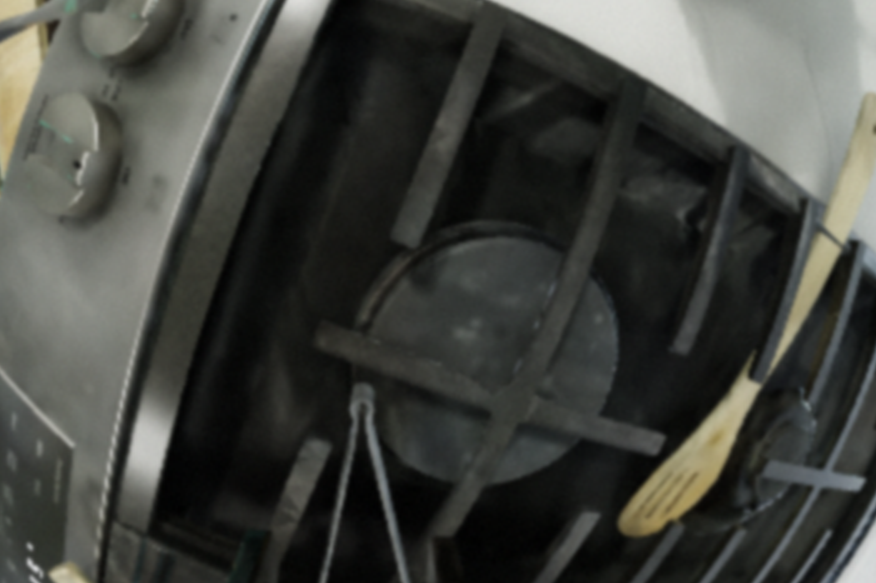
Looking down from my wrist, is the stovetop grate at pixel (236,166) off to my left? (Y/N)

Y

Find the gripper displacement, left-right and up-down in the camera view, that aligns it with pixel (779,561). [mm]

right by 335 millimetres / down by 181 millimetres

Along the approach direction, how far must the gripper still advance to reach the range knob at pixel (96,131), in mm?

55 millimetres

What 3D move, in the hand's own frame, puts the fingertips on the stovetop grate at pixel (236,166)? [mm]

left by 40 millimetres / up by 114 millimetres / forward by 44 millimetres

